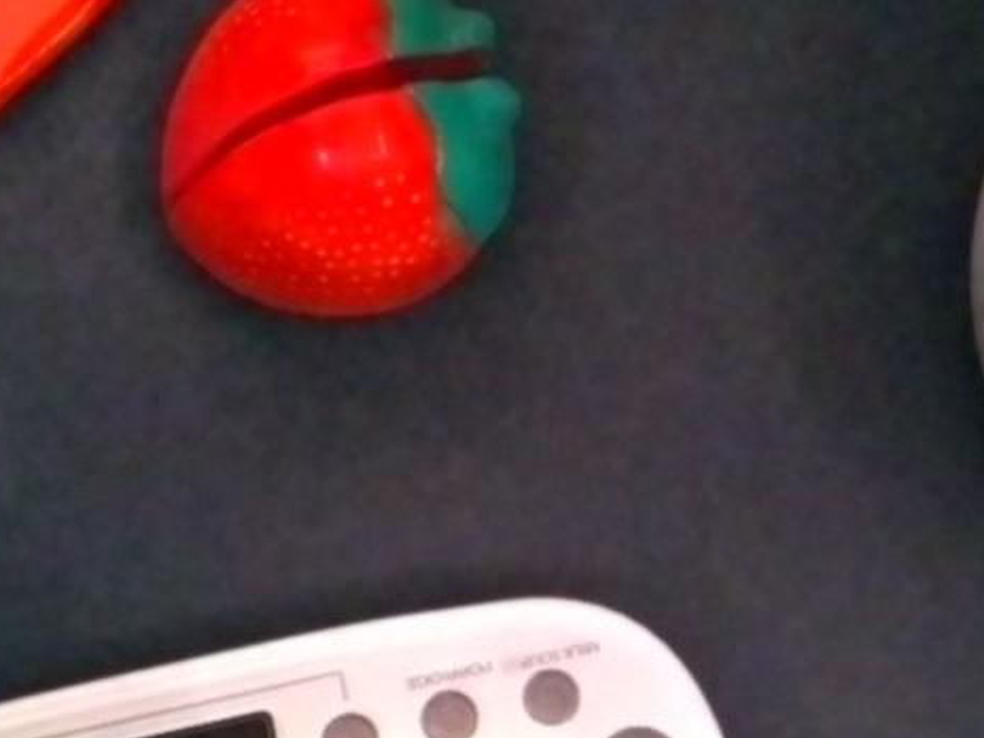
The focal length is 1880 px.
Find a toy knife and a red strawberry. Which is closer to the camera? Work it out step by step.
Toy knife: at (1, 1), depth: about 28.8 cm
Red strawberry: at (414, 202), depth: about 25.5 cm
Depths: 25.5 < 28.8
Closer: red strawberry
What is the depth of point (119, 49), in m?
0.296
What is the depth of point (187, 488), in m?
0.293
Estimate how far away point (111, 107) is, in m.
0.295
